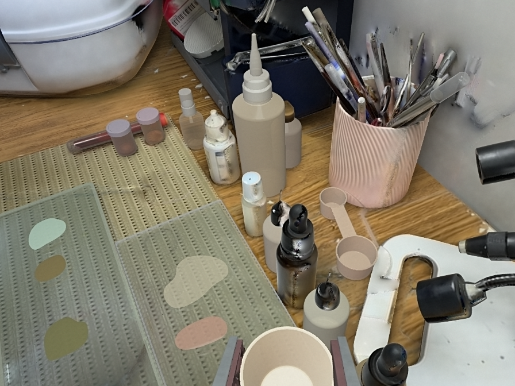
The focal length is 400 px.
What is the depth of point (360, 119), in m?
0.313
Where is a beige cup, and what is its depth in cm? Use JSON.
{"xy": [281, 378], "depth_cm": 18.3}
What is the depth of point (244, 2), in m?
0.307
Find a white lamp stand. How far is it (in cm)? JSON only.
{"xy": [481, 373], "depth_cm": 27.1}
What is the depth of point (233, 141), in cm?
37.6
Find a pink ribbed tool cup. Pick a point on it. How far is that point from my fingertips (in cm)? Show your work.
Where the fingertips would meet: at (287, 359), depth ≈ 17.1 cm
Pink ribbed tool cup: at (363, 168), depth ≈ 34.7 cm
Ahead = object depth - fingertip depth = 34.7 - 17.1 = 17.6 cm
Right of the fingertips ≈ 6.2 cm
Down from the fingertips ≈ -9.1 cm
Straight-line distance = sqrt(ahead^2 + right^2 + down^2) = sqrt(17.6^2 + 6.2^2 + (-9.1)^2) = 20.8 cm
